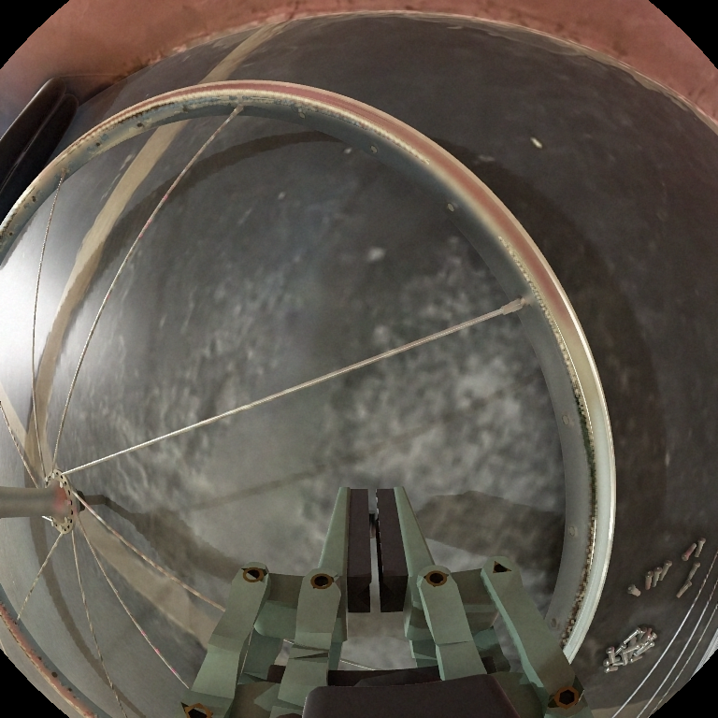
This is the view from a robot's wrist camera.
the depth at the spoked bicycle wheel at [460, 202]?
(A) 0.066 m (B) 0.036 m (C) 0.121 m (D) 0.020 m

(C) 0.121 m

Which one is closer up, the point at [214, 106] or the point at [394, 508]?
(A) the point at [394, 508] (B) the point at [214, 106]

(A) the point at [394, 508]

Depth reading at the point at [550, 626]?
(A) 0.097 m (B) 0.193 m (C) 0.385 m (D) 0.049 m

(A) 0.097 m

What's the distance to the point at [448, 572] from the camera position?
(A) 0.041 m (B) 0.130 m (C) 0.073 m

(C) 0.073 m

